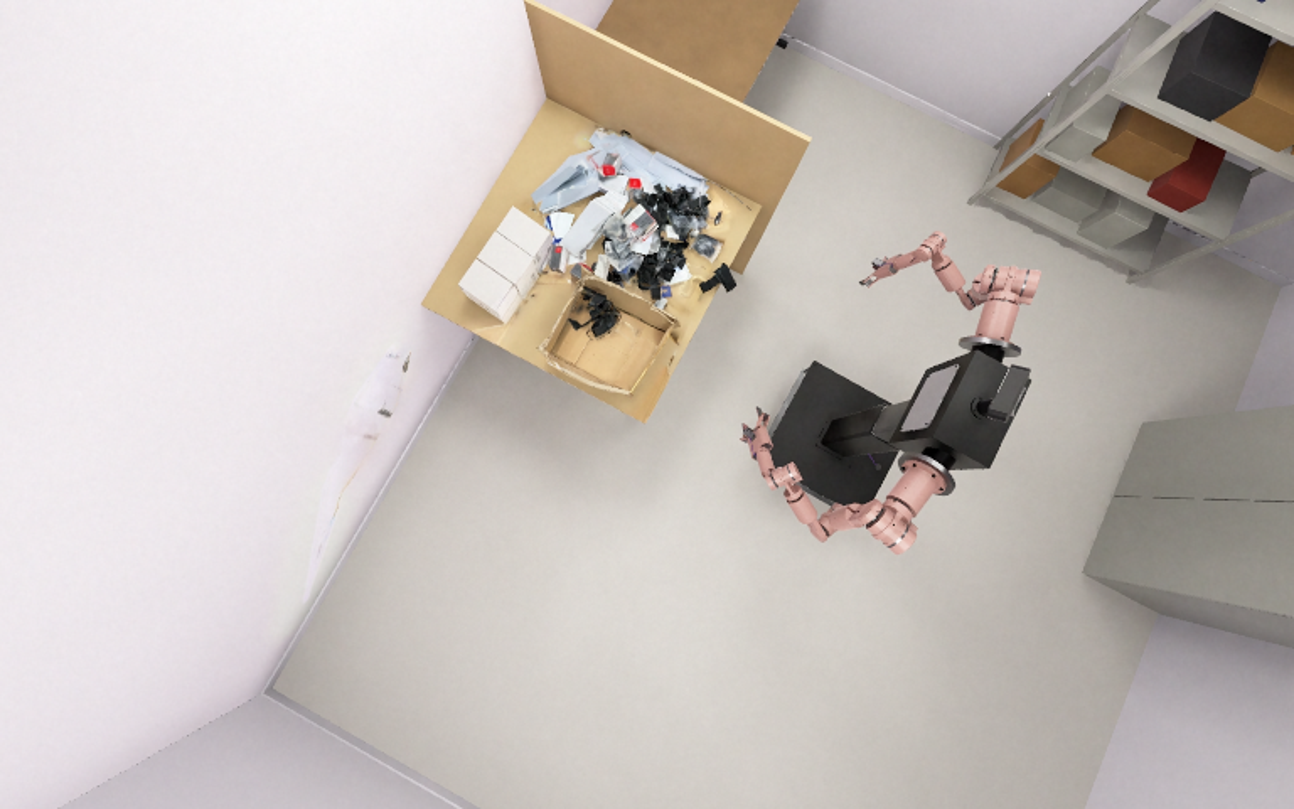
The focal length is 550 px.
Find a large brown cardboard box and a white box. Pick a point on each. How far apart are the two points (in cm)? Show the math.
Large brown cardboard box: pixel (622, 344), depth ≈ 229.1 cm
White box: pixel (509, 270), depth ≈ 216.6 cm
Offset across the image ≈ 51.7 cm
Depth offset = 229.1 − 216.6 = 12.5 cm
Straight-line distance = √(offset across the image² + depth offset²) = √(51.7² + 12.5²) = 53.2 cm
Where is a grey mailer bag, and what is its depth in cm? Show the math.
Pixel: (560, 191)
Edges: (537, 207), (584, 173)
Size in pixels = √((584 − 537)² + (207 − 173)²) = 58 px
True size ≈ 24.3 cm
Distance = focal length × true size ÷ size in pixels = 550 × 24.3 ÷ 58 = 230.4 cm
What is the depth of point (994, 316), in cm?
164.9
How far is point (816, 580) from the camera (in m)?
2.905
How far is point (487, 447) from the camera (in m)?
2.968
